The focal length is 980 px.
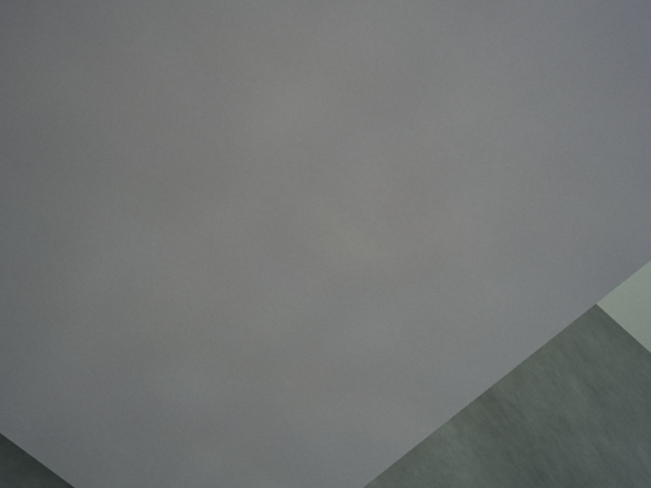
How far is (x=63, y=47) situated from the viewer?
153.1cm

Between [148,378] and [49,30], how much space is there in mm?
656

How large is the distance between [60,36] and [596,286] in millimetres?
953

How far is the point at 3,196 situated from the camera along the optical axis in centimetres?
165.9

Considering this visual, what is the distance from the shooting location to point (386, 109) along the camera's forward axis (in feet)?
4.99

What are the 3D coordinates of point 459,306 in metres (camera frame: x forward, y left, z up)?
(1.659, -0.227, -0.105)

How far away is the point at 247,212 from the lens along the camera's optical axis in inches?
63.92

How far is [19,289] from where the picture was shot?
1739 millimetres

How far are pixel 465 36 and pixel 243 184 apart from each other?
1.400 ft

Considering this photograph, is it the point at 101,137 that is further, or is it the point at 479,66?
the point at 101,137

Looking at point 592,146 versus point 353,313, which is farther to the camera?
point 353,313

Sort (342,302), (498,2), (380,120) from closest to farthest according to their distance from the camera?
(498,2), (380,120), (342,302)

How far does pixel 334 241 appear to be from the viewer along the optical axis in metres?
1.63

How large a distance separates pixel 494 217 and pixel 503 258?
77mm

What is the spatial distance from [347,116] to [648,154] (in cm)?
46.5

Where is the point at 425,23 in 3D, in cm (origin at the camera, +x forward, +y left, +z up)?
(145.6, -14.8, 32.8)

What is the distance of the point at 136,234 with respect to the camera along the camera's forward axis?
166.4 centimetres

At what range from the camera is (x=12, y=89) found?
157.1 centimetres

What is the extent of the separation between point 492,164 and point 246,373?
23.05 inches

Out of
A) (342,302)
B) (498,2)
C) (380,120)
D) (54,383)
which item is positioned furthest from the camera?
(54,383)

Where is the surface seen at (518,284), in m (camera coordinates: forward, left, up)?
(1.630, -0.319, -0.067)

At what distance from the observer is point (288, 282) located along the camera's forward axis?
167.4cm

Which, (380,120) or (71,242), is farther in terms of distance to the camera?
(71,242)
